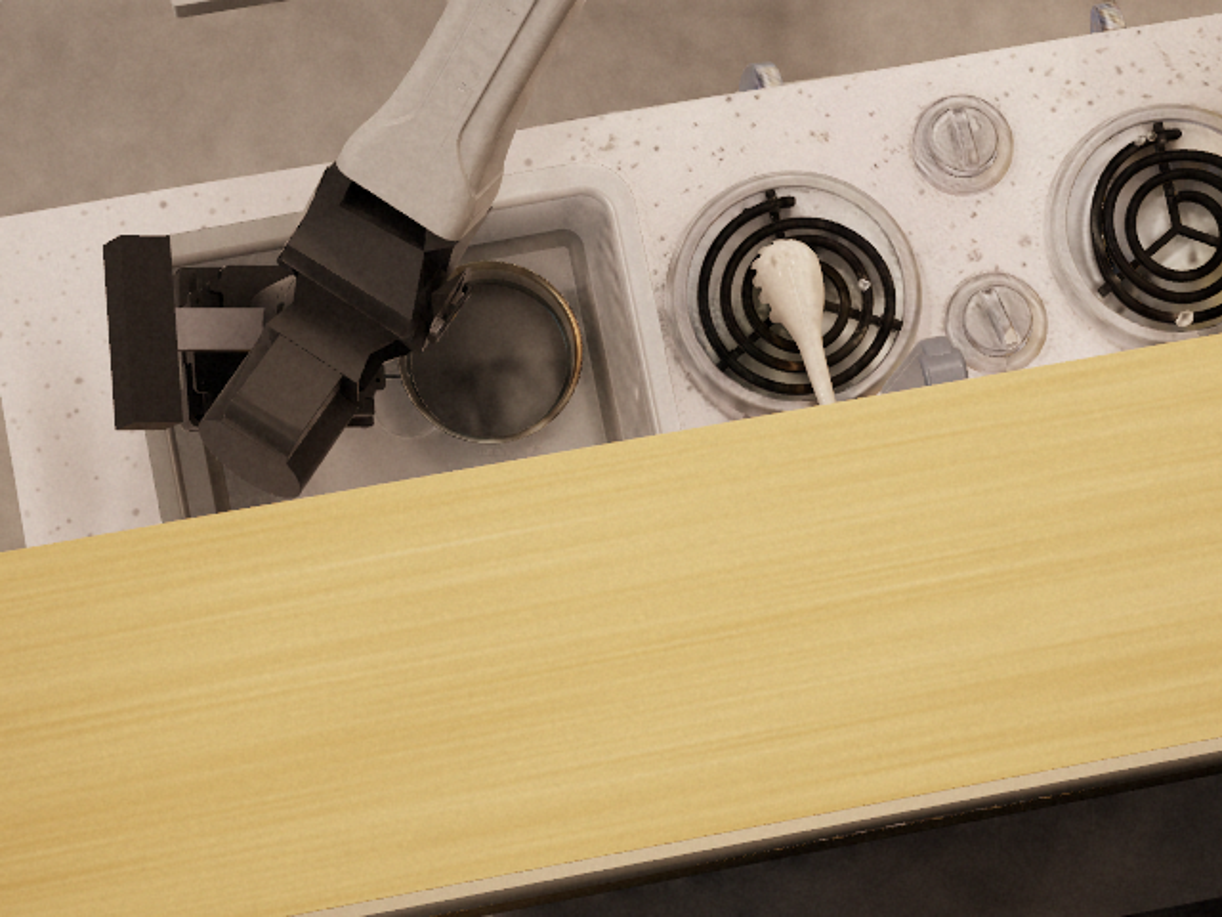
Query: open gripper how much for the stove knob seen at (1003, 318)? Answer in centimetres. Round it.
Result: 4
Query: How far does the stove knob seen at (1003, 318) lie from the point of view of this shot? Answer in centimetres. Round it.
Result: 184
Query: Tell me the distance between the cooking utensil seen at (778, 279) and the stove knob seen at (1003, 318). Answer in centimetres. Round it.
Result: 12
